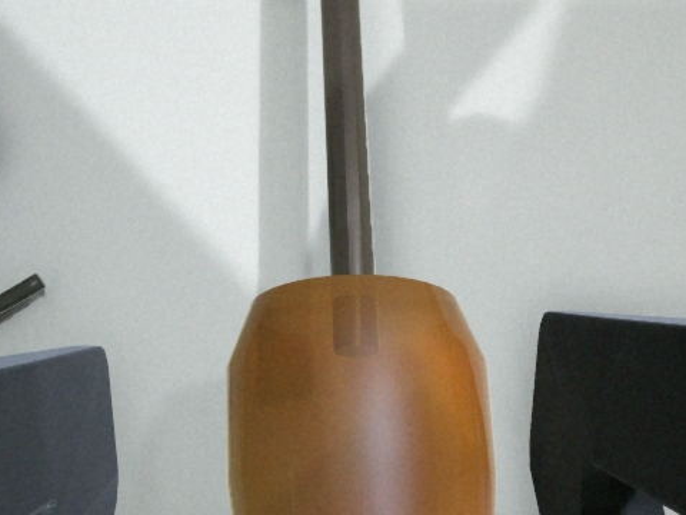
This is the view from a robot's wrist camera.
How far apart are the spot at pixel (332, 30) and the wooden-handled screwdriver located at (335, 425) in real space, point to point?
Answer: Straight-line distance, the spot at pixel (332, 30) to the wooden-handled screwdriver located at (335, 425): 4.4 cm.
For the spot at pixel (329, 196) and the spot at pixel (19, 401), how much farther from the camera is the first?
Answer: Along the optical axis, the spot at pixel (329, 196) is offset behind the spot at pixel (19, 401) by 3.4 cm.
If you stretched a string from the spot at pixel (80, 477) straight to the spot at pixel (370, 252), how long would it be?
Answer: The distance separating the spot at pixel (80, 477) and the spot at pixel (370, 252) is roughly 3.4 cm.
